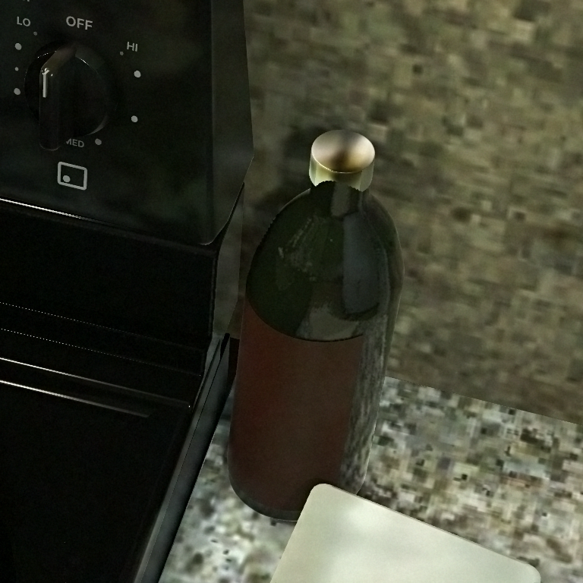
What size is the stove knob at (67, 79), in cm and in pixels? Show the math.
Physical span ~ 4.9 cm
Endpoints: (55, 40), (85, 135)
Span in pixels = sqrt((85 - 55)**2 + (135 - 40)**2) = 100 px
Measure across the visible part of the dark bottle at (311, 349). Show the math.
Physical span ~ 8.1 cm
Endpoints: (239, 335), (387, 364)
Span in pixels = sqrt((387 - 239)**2 + (364 - 335)**2) = 151 px
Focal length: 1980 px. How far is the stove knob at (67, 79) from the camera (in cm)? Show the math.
Distance = focal length * physical span / span in pixels = 1980 * 4.9 / 100 = 97.0 cm
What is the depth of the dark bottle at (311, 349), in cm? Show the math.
Distance = focal length * physical span / span in pixels = 1980 * 8.1 / 151 = 106.2 cm
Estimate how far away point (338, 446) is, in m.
1.079
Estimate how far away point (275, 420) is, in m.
1.061
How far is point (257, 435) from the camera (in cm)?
107.8
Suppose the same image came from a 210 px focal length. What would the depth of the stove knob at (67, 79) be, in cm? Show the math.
Distance = focal length * physical span / span in pixels = 210 * 4.9 / 100 = 10.3 cm
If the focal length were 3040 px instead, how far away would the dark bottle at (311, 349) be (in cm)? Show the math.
Distance = focal length * physical span / span in pixels = 3040 * 8.1 / 151 = 163.1 cm
